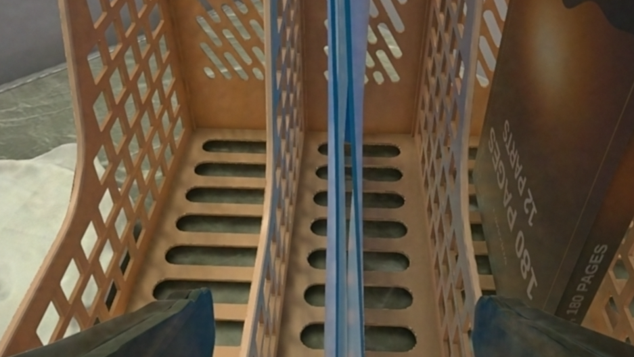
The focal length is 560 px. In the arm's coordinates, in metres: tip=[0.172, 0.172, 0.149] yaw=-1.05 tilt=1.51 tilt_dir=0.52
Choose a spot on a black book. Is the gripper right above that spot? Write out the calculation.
Black book: pixel (616, 11)
Where the gripper would land: below the picture
Error right in the picture ≈ 0.083 m
Error up in the picture ≈ 0.096 m
Picture right, in the arm's axes = (cos(yaw), sin(yaw)) = (cos(-1.05), sin(-1.05)) = (0.498, -0.867)
Picture up, in the arm's axes = (-sin(yaw), cos(yaw)) = (0.867, 0.498)
Move = error right × picture right + error up × picture up = 0.083 × (0.498, -0.867) + 0.096 × (0.867, 0.498) = (0.125, -0.024) m
Goal = tip + move = (0.172, 0.172) + (0.125, -0.024) = (0.297, 0.148) m
Length of the move = √(0.125² + (-0.024)²) = 0.127 m
Lined up (within 0.02 m)? 0.127 ≥ 0.02, so no
